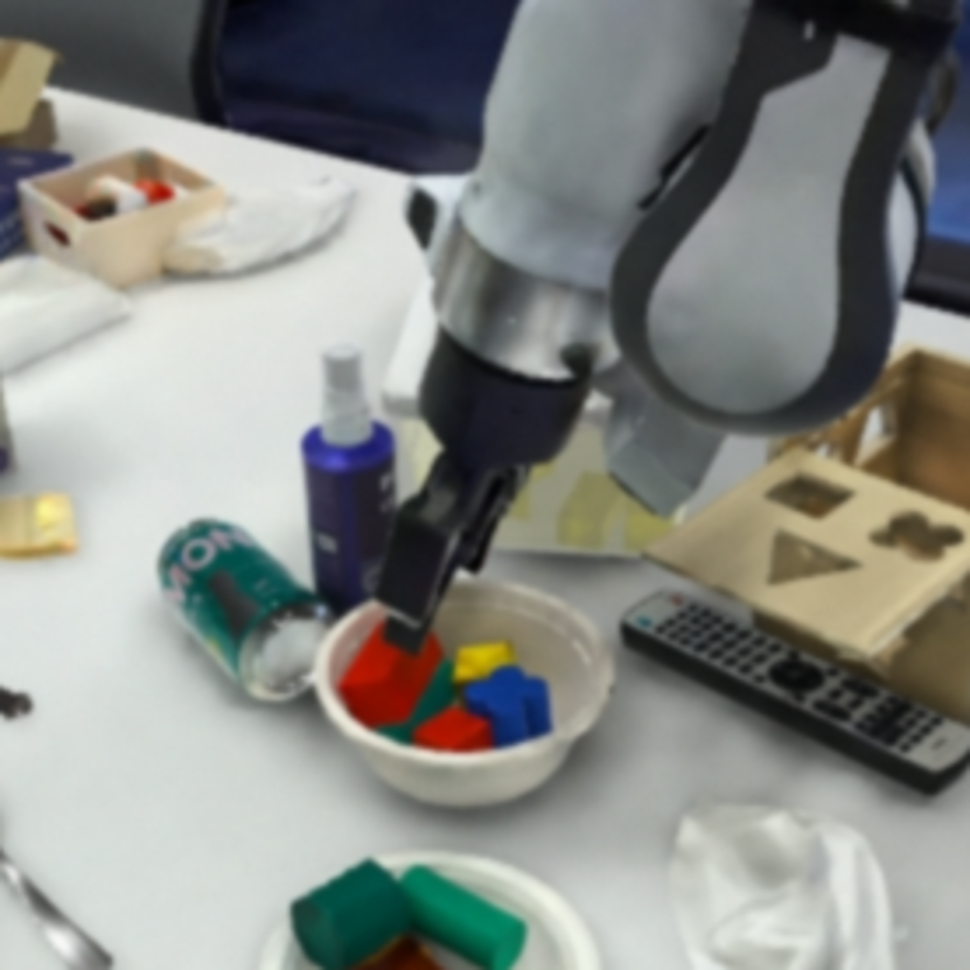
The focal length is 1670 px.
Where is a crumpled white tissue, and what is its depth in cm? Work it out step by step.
Position in the image: (744, 870)
Edge pixels: (686, 946), (885, 891)
Span in the image = √((885 - 686)² + (946 - 891)²) = 206 px
Physical span ≈ 9.5 cm
Distance from the camera = focal length × physical span / span in the image = 1670 × 9.5 / 206 = 77.0 cm
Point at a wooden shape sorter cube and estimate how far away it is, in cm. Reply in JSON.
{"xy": [943, 485], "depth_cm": 97.1}
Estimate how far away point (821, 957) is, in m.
0.727
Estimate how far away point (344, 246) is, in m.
1.449
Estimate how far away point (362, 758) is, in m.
0.893
